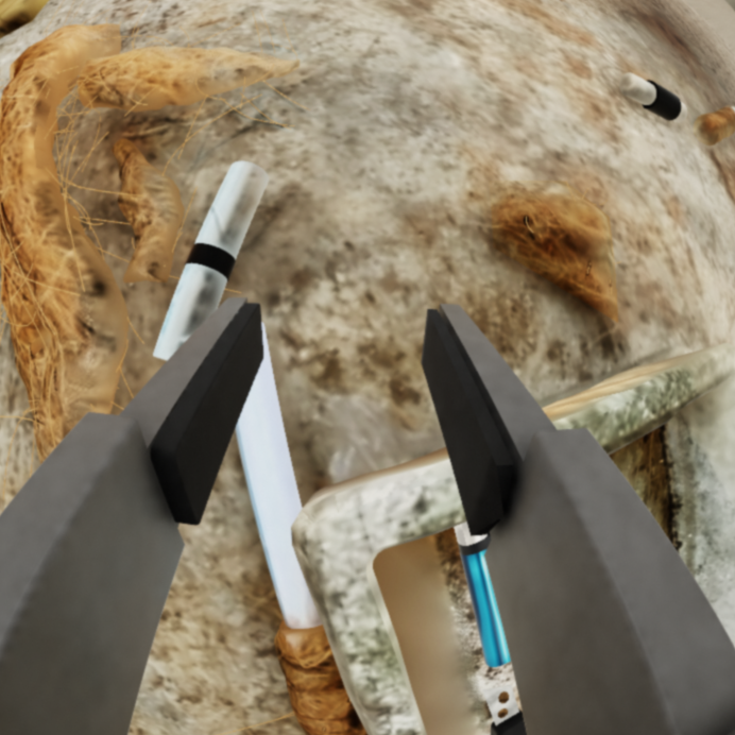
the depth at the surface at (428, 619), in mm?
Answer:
Somewhere near 139 millimeters.
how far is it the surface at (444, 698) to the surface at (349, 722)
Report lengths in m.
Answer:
approx 0.046 meters
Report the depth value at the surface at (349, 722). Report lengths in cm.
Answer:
I'd say 11.8 centimeters.
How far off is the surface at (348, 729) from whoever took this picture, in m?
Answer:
I'd say 0.116 meters.
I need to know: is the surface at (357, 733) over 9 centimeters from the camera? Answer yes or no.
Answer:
Yes
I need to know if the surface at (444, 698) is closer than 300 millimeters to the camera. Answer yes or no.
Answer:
Yes
